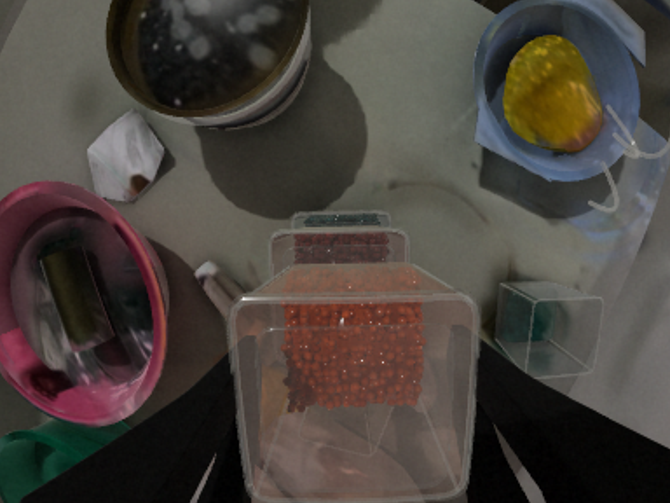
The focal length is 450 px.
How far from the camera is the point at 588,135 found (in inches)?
10.12

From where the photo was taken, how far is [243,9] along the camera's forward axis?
0.632ft

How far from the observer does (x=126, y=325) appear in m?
0.261

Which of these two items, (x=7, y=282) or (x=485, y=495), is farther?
(x=7, y=282)

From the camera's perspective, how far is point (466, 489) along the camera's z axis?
9.5 centimetres

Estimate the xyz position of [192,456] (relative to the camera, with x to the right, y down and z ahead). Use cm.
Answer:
(-2.3, 3.4, 6.5)

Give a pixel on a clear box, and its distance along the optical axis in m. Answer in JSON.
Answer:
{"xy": [571, 327], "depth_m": 0.264}

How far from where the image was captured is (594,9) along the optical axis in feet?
0.731

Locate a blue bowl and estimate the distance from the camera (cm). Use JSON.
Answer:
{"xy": [583, 27], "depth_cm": 23.4}

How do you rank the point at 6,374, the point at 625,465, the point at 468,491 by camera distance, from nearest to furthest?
the point at 625,465
the point at 468,491
the point at 6,374

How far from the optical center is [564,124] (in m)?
0.255

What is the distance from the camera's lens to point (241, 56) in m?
0.197

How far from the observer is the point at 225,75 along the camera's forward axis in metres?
0.199

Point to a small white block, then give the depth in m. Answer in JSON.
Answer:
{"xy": [123, 156], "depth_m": 0.281}

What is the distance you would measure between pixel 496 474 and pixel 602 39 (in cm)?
27.3

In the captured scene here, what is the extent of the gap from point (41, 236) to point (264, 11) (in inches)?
8.13

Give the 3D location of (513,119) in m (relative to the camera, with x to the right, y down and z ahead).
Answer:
(0.113, -0.082, 0.258)

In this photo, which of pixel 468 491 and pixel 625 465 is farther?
pixel 468 491

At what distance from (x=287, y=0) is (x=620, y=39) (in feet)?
0.697

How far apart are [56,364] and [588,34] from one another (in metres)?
0.429
